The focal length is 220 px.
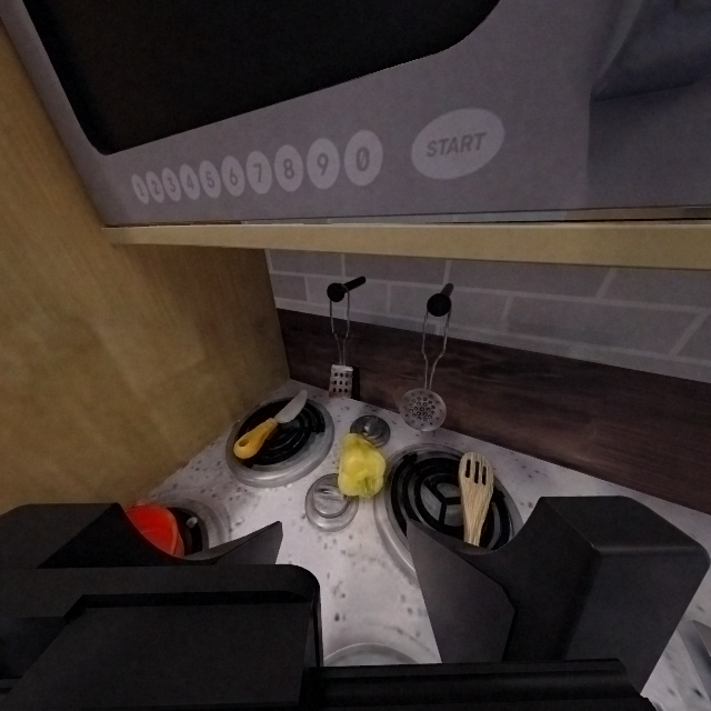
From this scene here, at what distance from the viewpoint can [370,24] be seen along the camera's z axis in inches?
2.59

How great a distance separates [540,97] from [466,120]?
0.053 ft

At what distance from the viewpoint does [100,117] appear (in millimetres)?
130

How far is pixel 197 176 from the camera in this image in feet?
0.361

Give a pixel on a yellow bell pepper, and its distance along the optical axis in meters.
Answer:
[361, 453], 0.213 meters

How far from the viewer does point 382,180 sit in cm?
7.6

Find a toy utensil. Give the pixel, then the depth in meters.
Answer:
(254, 436), 0.254 meters

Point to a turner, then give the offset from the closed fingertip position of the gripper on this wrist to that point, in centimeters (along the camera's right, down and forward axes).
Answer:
(337, 392), offset (-1.6, -5.6, 14.0)

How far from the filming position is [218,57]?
0.088 m

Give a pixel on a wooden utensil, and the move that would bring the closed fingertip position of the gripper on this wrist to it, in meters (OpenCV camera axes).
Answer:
(471, 506), offset (0.109, 0.033, 0.067)

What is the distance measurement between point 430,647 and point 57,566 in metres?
0.218

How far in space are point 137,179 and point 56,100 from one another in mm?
66

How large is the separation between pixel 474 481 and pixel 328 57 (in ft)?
0.972

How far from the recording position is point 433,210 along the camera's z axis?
7.3cm

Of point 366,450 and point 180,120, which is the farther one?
point 366,450

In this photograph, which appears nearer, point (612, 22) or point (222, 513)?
point (612, 22)

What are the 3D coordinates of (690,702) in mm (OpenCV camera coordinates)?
(193, 200, 130)

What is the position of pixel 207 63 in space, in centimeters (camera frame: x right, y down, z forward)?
(-6.0, -11.8, 9.1)

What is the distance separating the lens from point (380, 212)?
0.081 meters

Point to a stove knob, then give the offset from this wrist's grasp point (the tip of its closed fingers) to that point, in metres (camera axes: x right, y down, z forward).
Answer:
(329,501), offset (-0.019, 0.039, 0.083)

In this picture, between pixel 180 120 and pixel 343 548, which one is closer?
pixel 180 120

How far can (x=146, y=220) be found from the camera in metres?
0.144
